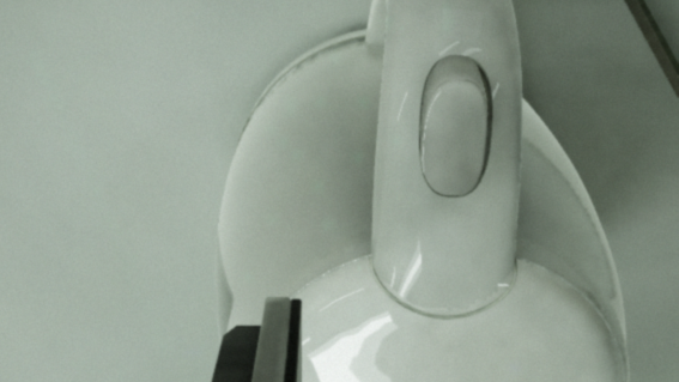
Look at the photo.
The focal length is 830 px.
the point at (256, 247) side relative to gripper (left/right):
Left.
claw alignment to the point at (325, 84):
Left 3.2 cm / up 1.3 cm.
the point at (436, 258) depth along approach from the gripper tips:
4.7 cm.
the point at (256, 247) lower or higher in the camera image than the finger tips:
Higher.
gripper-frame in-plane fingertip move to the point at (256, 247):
Left 5.3 cm / down 2.0 cm.
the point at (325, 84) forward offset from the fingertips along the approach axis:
18.2 cm.
